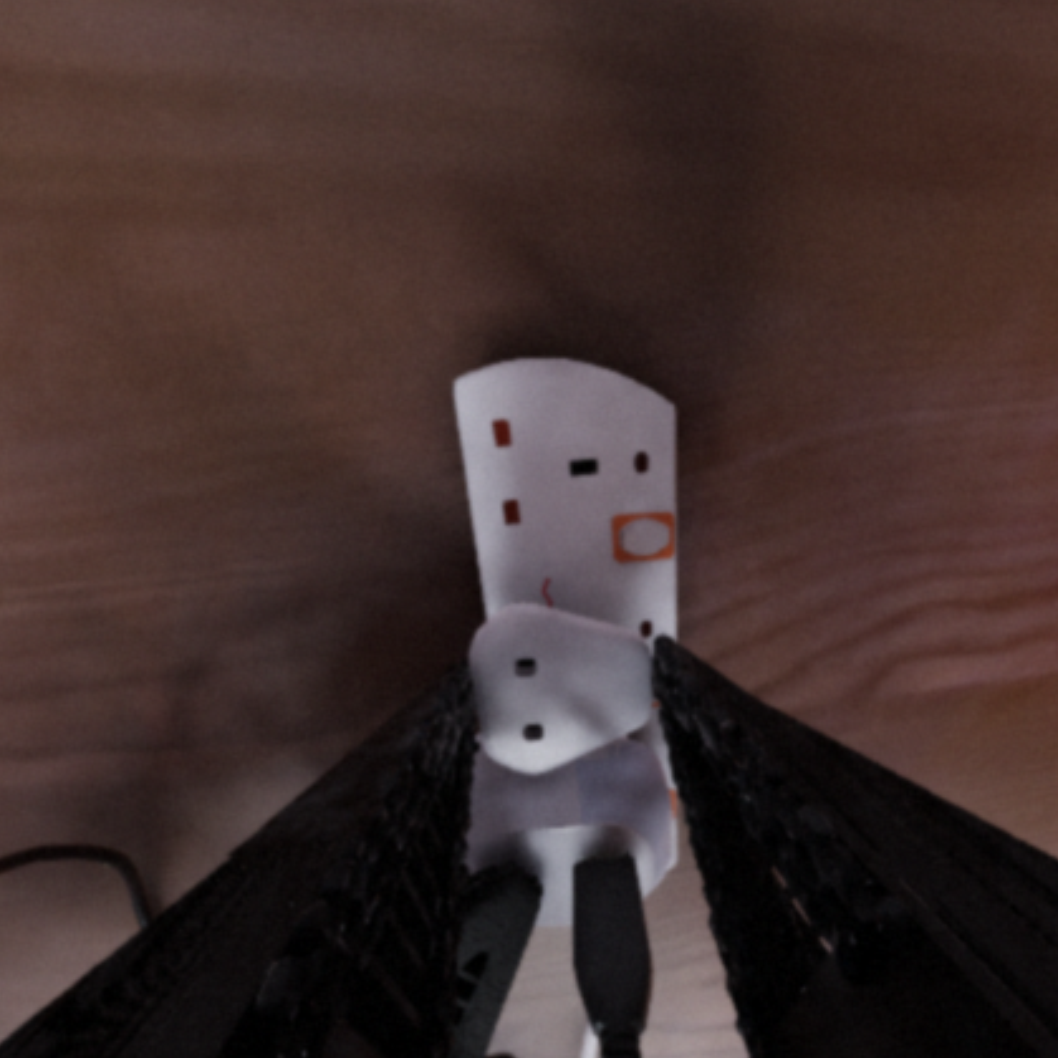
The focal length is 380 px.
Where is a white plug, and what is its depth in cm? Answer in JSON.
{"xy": [523, 703], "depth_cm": 9.3}
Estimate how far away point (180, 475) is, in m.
0.123
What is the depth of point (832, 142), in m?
0.116
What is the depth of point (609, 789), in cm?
10.4
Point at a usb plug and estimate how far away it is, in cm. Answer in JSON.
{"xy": [617, 973], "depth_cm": 7.7}
